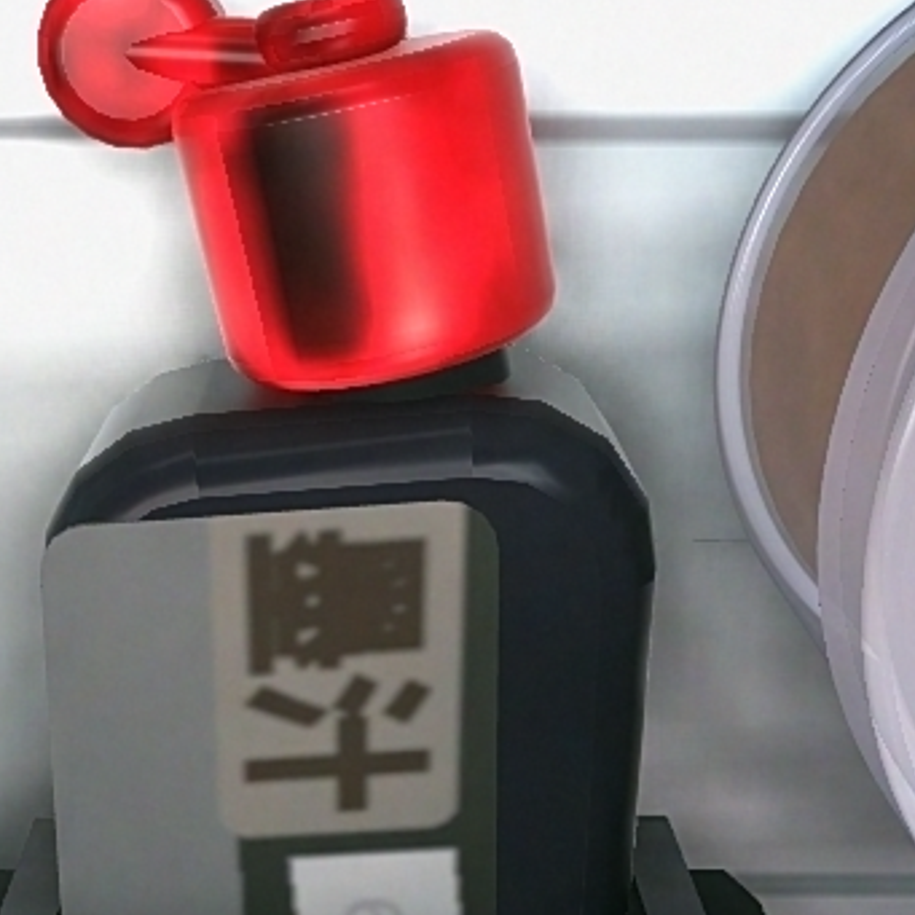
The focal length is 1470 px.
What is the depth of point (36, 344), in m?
0.139
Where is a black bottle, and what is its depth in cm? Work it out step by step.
Location: (250, 669)
Opposite edges: (43, 553), (654, 549)
Size in pixels = sqrt((654 - 43)**2 + (553 - 549)**2) = 611 px
Physical size ~ 4.7 cm
Depth = focal length * physical size / size in pixels = 1470 * 4.7 / 611 = 11.3 cm
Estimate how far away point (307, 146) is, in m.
0.103
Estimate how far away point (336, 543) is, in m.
0.112
